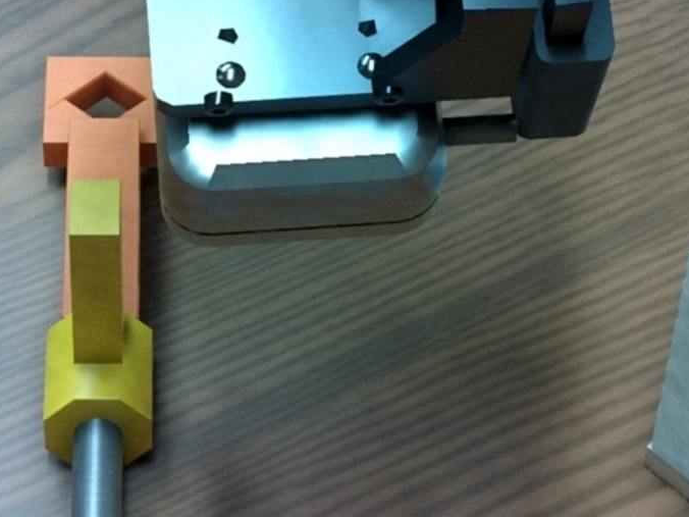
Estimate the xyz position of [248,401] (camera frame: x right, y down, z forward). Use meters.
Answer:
(-0.021, 0.031, 0.558)

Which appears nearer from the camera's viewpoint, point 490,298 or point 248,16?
point 248,16

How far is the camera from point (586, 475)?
0.547 m

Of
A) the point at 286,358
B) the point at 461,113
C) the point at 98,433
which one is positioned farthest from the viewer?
the point at 461,113

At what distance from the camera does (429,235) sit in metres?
0.596

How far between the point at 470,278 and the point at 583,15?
24.2 centimetres

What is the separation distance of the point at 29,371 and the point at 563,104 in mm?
220

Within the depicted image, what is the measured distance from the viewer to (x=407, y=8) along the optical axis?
0.370 metres

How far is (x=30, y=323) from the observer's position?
57.1 centimetres

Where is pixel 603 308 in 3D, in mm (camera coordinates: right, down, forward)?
(58, 11, 582)

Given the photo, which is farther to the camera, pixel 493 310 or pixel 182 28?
pixel 493 310

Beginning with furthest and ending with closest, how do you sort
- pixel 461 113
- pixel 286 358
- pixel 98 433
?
pixel 461 113
pixel 286 358
pixel 98 433

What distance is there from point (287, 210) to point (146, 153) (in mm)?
222

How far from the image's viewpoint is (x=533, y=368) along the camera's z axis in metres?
0.568

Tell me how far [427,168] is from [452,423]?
0.621ft

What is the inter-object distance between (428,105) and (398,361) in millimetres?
198

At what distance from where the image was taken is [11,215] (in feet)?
1.950

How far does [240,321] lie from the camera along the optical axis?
22.60 inches

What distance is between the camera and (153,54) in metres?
0.366

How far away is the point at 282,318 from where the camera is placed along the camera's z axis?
57.5cm

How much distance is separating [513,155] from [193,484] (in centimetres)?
12.7

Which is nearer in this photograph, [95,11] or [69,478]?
[69,478]

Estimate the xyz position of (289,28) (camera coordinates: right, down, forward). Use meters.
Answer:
(-0.008, -0.033, 0.368)
